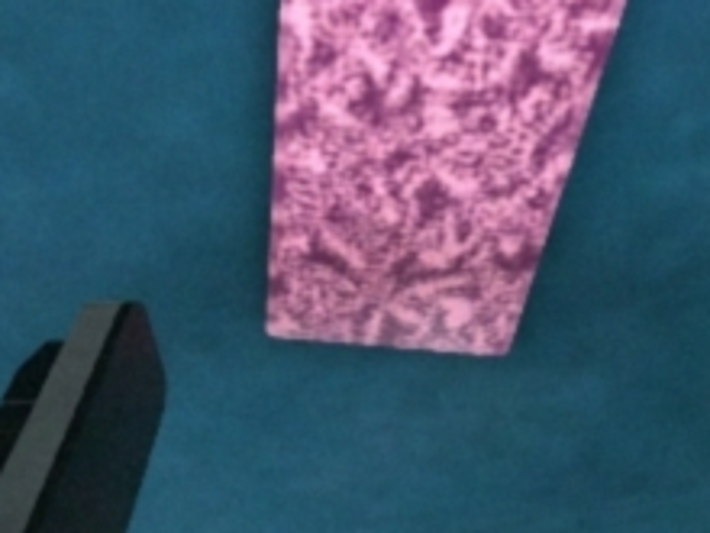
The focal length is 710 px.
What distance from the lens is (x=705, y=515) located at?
218mm

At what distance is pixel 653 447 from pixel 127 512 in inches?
6.08

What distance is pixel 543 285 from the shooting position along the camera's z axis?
0.162 meters

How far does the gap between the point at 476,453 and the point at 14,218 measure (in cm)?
13.2

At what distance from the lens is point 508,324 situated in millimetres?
162

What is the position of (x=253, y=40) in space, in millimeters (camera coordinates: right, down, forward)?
(-18, -40, 128)

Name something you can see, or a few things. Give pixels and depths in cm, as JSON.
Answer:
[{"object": "pink card", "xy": [414, 85], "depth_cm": 12.7}]

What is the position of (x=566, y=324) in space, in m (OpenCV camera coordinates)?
(0.051, 0.014, 0.170)

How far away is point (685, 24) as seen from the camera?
0.124m

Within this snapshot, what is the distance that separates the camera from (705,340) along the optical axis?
0.172 metres

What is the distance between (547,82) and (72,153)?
92 millimetres

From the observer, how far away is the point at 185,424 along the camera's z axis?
0.638 ft

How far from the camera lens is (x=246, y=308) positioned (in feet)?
0.552

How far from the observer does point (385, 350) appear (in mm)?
176
